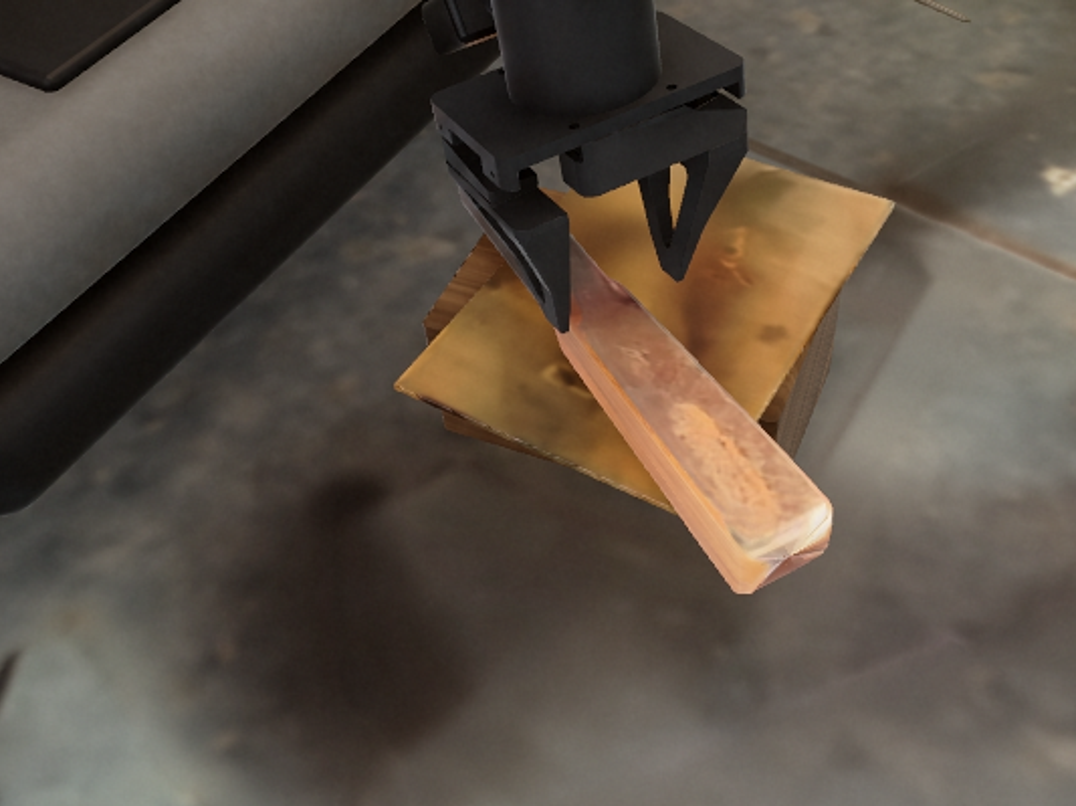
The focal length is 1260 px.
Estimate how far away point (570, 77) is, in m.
0.432
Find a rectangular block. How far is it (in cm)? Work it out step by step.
Pixel: (683, 407)
Opposite edges: (628, 444), (715, 380)
Apparent span = √((715 − 628)² + (444 − 380)²) = 108 px
True span ≈ 4.7 cm
Depth = focal length × true span ÷ apparent span = 1260 × 4.7 ÷ 108 = 54.8 cm
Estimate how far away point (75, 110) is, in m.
0.577
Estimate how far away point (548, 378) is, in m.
0.586
